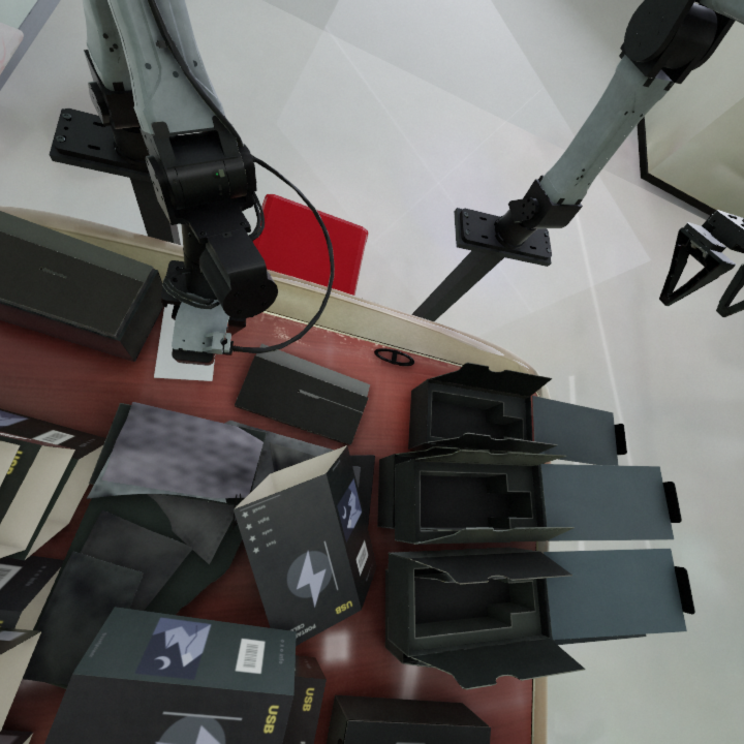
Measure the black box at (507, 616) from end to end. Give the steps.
True span ≈ 37.7 cm
Edges: (387, 622), (694, 609)
Apparent span = sqrt((694 - 387)^2 + (622 - 609)^2) = 307 px
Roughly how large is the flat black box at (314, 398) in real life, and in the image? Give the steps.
True span ≈ 16.7 cm
Edges: (247, 374), (361, 416)
Apparent span = sqrt((361 - 247)^2 + (416 - 374)^2) = 121 px
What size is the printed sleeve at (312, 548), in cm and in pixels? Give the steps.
True span ≈ 18.8 cm
Edges: (287, 468), (336, 624)
Apparent span = sqrt((336 - 287)^2 + (624 - 468)^2) = 164 px
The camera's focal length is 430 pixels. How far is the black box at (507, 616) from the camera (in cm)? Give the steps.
Distance from the camera = focal length * true span / apparent span = 430 * 37.7 / 307 = 52.8 cm
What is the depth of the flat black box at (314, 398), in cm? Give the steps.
Distance from the camera = focal length * true span / apparent span = 430 * 16.7 / 121 = 59.3 cm
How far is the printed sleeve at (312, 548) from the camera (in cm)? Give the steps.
Distance from the camera = focal length * true span / apparent span = 430 * 18.8 / 164 = 49.3 cm
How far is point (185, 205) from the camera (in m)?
0.384
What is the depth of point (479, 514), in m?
0.583
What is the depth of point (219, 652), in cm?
40.6
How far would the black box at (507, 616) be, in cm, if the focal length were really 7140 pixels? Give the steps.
Distance from the camera = focal length * true span / apparent span = 7140 * 37.7 / 307 = 876.8 cm
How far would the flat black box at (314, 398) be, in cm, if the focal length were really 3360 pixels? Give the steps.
Distance from the camera = focal length * true span / apparent span = 3360 * 16.7 / 121 = 463.7 cm
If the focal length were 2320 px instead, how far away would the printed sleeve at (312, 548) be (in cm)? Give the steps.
Distance from the camera = focal length * true span / apparent span = 2320 * 18.8 / 164 = 266.0 cm
